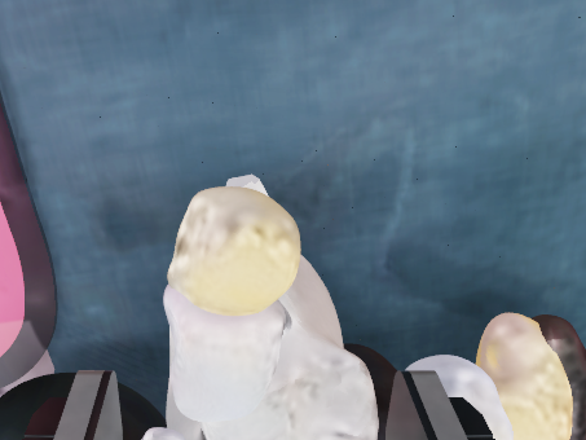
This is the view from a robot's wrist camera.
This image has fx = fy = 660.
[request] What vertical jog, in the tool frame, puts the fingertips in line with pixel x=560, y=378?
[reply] 16 mm down
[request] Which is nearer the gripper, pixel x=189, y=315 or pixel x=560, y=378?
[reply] pixel x=189, y=315
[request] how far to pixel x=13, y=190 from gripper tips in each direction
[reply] 65 mm left, then 19 mm up, then 73 mm forward
